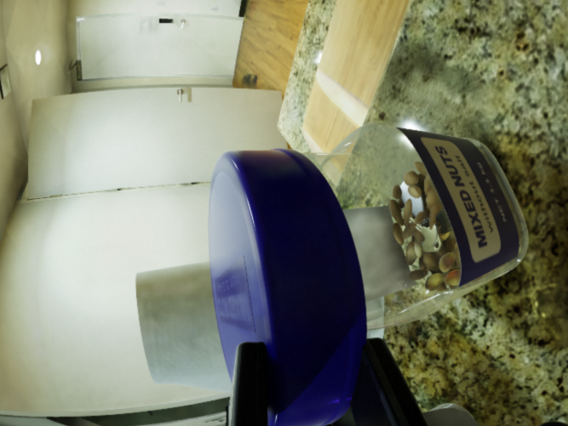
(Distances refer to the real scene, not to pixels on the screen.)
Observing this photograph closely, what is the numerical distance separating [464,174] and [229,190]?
0.148m

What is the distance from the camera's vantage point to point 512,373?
0.182 m

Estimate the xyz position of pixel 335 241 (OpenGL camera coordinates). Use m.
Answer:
(0.013, -0.007, -0.071)

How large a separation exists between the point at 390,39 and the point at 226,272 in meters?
0.450

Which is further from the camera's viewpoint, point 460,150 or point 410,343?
point 410,343

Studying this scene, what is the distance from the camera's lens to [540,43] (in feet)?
0.464

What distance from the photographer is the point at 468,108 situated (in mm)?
221

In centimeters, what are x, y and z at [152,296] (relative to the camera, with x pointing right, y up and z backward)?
(-12.7, -8.1, -26.1)

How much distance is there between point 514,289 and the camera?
0.191 meters

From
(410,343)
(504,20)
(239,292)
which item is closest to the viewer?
(239,292)

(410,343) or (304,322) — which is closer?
(304,322)

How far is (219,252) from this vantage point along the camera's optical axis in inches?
4.84

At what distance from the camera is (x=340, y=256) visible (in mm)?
69

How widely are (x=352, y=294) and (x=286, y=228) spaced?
22mm

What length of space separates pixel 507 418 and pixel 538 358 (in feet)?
0.242

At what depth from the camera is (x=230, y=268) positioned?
0.330 ft

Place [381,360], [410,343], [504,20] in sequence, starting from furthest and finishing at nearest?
[410,343] → [504,20] → [381,360]

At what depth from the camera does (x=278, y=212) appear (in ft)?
0.232

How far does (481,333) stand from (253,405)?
269 mm

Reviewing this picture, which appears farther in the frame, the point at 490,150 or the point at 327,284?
the point at 490,150

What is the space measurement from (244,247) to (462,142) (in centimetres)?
18.9

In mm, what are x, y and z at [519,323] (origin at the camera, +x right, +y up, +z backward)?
(201, -91, -184)

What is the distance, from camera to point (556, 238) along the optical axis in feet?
0.515
